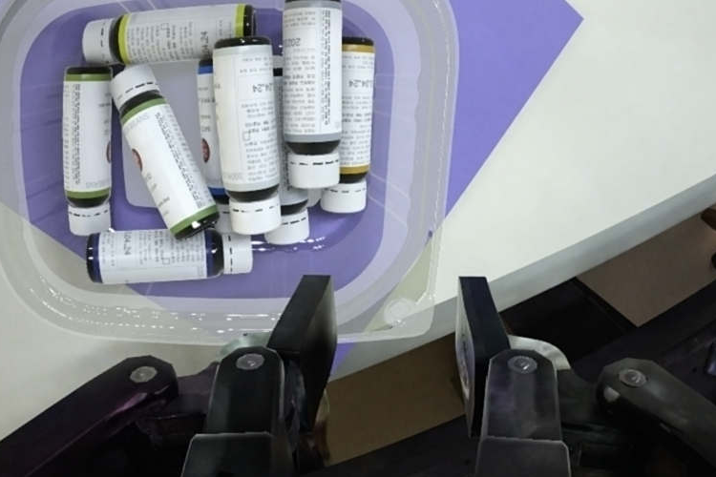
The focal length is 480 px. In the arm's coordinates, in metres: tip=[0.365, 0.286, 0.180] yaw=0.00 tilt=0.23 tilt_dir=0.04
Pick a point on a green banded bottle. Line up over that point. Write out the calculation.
Green banded bottle: pixel (196, 215)
Going straight down, the gripper lands at: (354, 207)
Offset right in the image ~ -0.068 m
Offset up in the image ~ 0.006 m
Image right, in the arm's axes = (cos(yaw), sin(yaw)) = (cos(0.00), sin(0.00)) = (1.000, 0.000)
Image up, in the arm's axes = (-sin(yaw), cos(yaw)) = (0.000, 1.000)
Move = offset right * image right + offset up * image up = -0.068 * (1.000, 0.000) + 0.006 * (0.000, 1.000) = (-0.068, 0.006) m
New position = tip + move = (0.365, 0.286) + (-0.068, 0.006) = (0.297, 0.292) m
Length of the move = sqrt((-0.068)**2 + 0.006**2) = 0.068 m
Lined up before moving (within 0.02 m)? 0.068 >= 0.02, so no
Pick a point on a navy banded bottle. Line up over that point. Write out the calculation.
Navy banded bottle: pixel (144, 261)
Going straight down, the gripper lands at: (354, 207)
Offset right in the image ~ -0.096 m
Offset up in the image ~ -0.014 m
Image right, in the arm's axes = (cos(yaw), sin(yaw)) = (cos(0.00), sin(0.00)) = (1.000, 0.000)
Image up, in the arm's axes = (-sin(yaw), cos(yaw)) = (0.000, 1.000)
Move = offset right * image right + offset up * image up = -0.096 * (1.000, 0.000) + (-0.014) * (0.000, 1.000) = (-0.096, -0.014) m
New position = tip + move = (0.365, 0.286) + (-0.096, -0.014) = (0.269, 0.272) m
Length of the move = sqrt((-0.096)**2 + (-0.014)**2) = 0.097 m
Lined up before moving (within 0.02 m)? 0.097 >= 0.02, so no
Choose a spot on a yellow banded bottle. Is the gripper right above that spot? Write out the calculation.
Yellow banded bottle: pixel (138, 30)
Going straight down, the gripper lands at: (354, 207)
Offset right in the image ~ -0.091 m
Offset up in the image ~ 0.085 m
Image right, in the arm's axes = (cos(yaw), sin(yaw)) = (cos(0.00), sin(0.00)) = (1.000, 0.000)
Image up, in the arm's axes = (-sin(yaw), cos(yaw)) = (0.000, 1.000)
Move = offset right * image right + offset up * image up = -0.091 * (1.000, 0.000) + 0.085 * (0.000, 1.000) = (-0.091, 0.085) m
New position = tip + move = (0.365, 0.286) + (-0.091, 0.085) = (0.274, 0.371) m
Length of the move = sqrt((-0.091)**2 + 0.085**2) = 0.125 m
Lined up (within 0.02 m)? 0.125 >= 0.02, so no
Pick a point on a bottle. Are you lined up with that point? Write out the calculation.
Bottle: pixel (249, 125)
Going straight down, the gripper lands at: (354, 207)
Offset right in the image ~ -0.041 m
Offset up in the image ~ 0.042 m
Image right, in the arm's axes = (cos(yaw), sin(yaw)) = (cos(0.00), sin(0.00)) = (1.000, 0.000)
Image up, in the arm's axes = (-sin(yaw), cos(yaw)) = (0.000, 1.000)
Move = offset right * image right + offset up * image up = -0.041 * (1.000, 0.000) + 0.042 * (0.000, 1.000) = (-0.041, 0.042) m
New position = tip + move = (0.365, 0.286) + (-0.041, 0.042) = (0.324, 0.328) m
Length of the move = sqrt((-0.041)**2 + 0.042**2) = 0.059 m
Lined up (within 0.02 m)? 0.059 >= 0.02, so no
